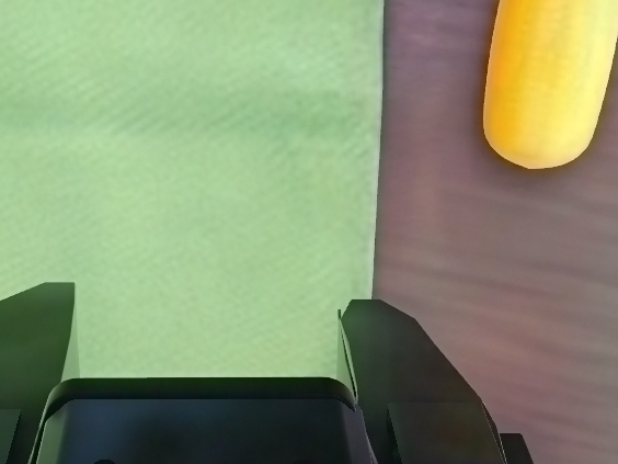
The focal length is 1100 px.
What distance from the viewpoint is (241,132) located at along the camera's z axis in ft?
0.65

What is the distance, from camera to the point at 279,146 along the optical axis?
7.82 inches

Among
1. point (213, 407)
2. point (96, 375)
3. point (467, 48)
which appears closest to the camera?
point (213, 407)

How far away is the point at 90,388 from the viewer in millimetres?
96

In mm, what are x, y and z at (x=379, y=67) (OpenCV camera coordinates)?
(12, -29, 193)

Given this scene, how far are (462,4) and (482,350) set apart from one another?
0.06 meters

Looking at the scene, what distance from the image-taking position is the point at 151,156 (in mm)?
203

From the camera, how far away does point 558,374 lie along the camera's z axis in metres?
0.20

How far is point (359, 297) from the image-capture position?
20.2 cm

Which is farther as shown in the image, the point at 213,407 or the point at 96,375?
the point at 96,375

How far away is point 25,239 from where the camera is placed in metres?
0.21

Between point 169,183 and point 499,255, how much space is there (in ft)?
0.20

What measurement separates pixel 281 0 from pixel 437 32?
0.091 ft

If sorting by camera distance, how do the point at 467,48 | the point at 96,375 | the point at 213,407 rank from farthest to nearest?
the point at 96,375
the point at 467,48
the point at 213,407

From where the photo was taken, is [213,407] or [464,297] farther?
[464,297]

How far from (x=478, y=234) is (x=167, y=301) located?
59mm

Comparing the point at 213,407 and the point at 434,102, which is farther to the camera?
the point at 434,102

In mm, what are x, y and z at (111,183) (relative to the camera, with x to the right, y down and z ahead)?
(-37, -9, 206)

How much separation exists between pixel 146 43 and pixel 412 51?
4.8 centimetres

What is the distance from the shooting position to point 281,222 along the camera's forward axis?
0.663 feet

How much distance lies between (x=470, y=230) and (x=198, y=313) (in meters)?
0.05

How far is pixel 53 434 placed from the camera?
92 millimetres

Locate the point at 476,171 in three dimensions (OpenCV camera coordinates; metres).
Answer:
(0.029, -0.011, 0.197)
